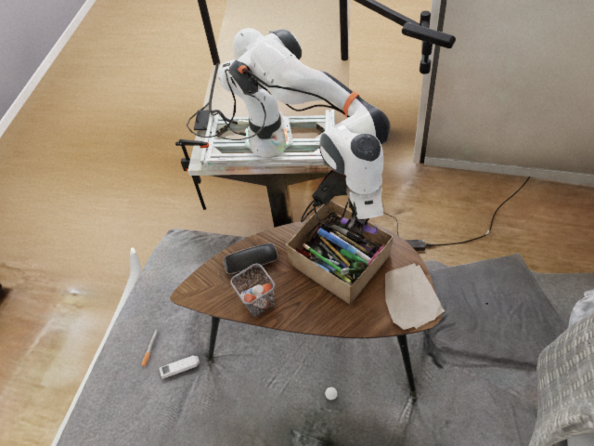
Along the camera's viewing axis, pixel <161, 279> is 2.26 m out.
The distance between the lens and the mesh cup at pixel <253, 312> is 1.60 m.
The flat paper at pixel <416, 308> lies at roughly 1.57 m from the camera.
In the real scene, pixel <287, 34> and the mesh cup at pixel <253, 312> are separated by 0.77 m, point to point.
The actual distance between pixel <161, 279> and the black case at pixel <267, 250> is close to 0.75 m.
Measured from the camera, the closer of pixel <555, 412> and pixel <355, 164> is pixel <355, 164>.
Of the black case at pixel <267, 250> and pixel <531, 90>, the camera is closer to the black case at pixel <267, 250>.
